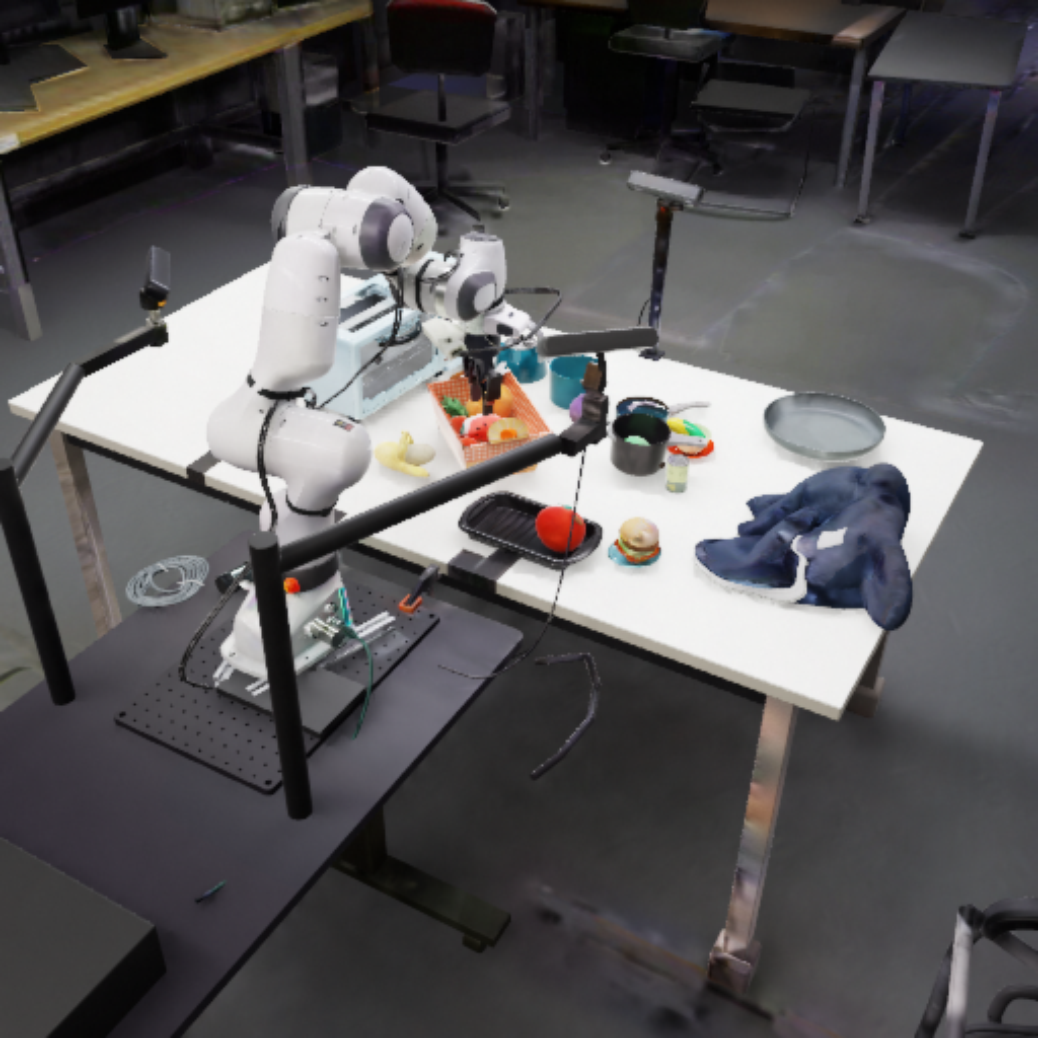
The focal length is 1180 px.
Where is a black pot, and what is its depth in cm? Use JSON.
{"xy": [619, 428], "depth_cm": 233.1}
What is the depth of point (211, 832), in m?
1.624
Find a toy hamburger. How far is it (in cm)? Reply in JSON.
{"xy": [633, 544], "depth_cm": 204.3}
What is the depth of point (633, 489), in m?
2.269
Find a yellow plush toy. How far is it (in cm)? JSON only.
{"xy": [394, 459], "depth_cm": 228.1}
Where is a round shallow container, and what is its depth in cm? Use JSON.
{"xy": [852, 432], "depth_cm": 244.5}
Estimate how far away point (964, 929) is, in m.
1.609
